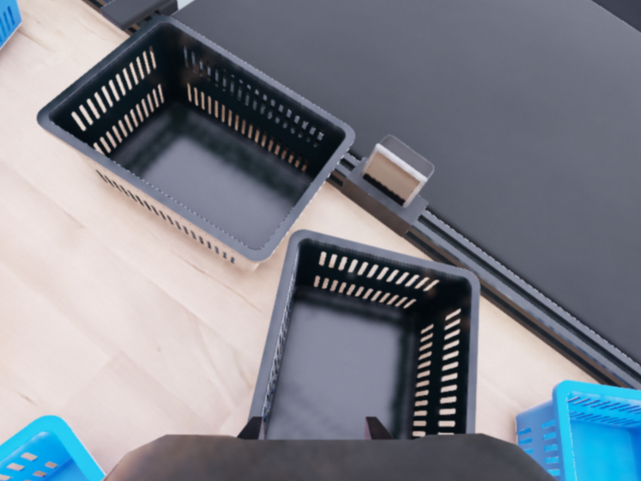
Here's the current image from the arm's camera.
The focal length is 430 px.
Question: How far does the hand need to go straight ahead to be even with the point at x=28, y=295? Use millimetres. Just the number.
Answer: 124

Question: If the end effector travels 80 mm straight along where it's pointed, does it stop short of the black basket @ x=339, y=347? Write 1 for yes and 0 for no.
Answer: 1

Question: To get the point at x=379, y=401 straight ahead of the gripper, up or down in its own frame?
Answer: down

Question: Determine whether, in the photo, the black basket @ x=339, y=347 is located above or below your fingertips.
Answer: above

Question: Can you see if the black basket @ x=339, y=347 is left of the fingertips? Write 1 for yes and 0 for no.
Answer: 0

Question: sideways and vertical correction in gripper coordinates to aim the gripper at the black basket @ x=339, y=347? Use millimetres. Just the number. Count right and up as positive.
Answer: (18, -48)

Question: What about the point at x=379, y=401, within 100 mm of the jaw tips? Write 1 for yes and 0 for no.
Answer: 0

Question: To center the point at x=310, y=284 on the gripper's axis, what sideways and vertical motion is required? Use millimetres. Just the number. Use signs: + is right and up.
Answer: (-1, -11)

